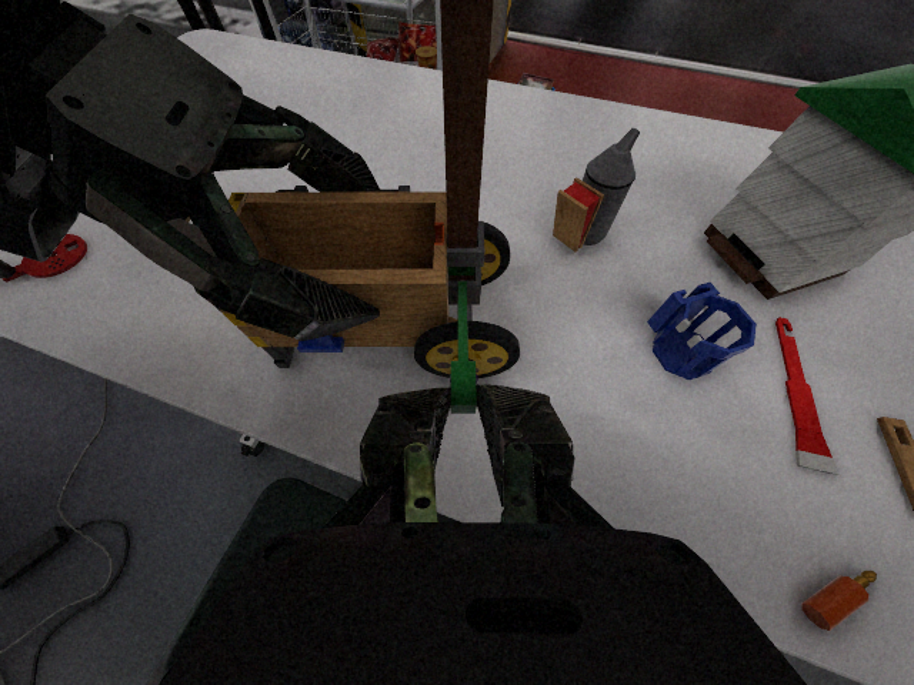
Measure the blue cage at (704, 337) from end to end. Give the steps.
True size ≈ 6.6 cm
Endpoints: (675, 291), (721, 364)
Size in pixels = √((721 − 675)² + (364 − 291)²) = 86 px
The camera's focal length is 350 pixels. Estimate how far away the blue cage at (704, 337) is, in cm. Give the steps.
Distance = focal length × true size / size in pixels = 350 × 6.6 / 86 = 26.9 cm
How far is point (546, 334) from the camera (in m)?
0.322
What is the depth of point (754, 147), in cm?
46.1
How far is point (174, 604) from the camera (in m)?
0.855
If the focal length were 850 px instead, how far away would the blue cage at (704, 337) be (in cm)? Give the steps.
Distance = focal length × true size / size in pixels = 850 × 6.6 / 86 = 65.2 cm
